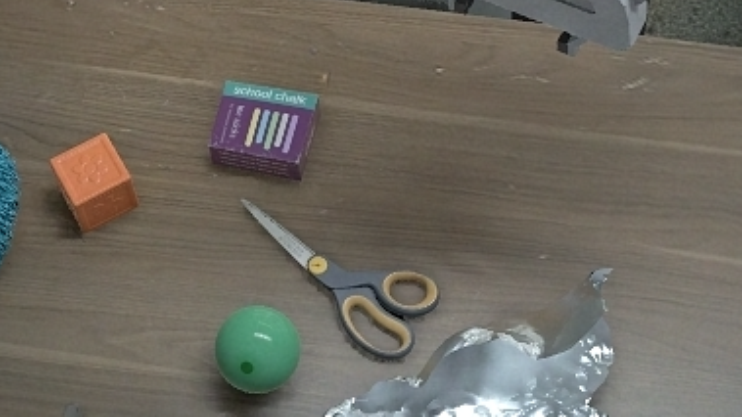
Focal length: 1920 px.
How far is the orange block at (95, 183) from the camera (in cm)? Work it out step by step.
True span ≈ 7.3 cm
Edges: (76, 146), (113, 218)
Span in pixels = √((113 - 76)² + (218 - 146)²) = 81 px
Distance from the camera = focal length × true span / span in pixels = 1920 × 7.3 / 81 = 173.0 cm
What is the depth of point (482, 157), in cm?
170.6
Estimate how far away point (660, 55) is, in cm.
175.2
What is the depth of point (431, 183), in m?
1.696
